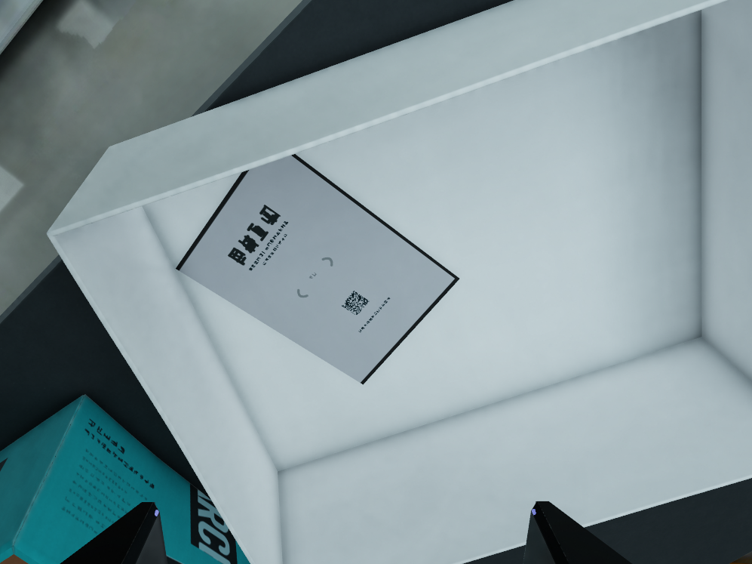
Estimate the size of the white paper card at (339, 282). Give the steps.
Real size ~ 16.7 cm
Edge pixels: (221, 201), (411, 332)
Size in the image = sqrt((411 - 221)**2 + (332 - 201)**2) = 231 px
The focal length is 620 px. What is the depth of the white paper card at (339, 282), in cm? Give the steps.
Depth = focal length * real size / size in the image = 620 * 16.7 / 231 = 44.8 cm
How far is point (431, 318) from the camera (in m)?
0.47
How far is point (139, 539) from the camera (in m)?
0.13
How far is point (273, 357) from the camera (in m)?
0.47
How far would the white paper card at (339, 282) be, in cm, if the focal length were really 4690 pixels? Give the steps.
Depth = focal length * real size / size in the image = 4690 * 16.7 / 231 = 339.1 cm
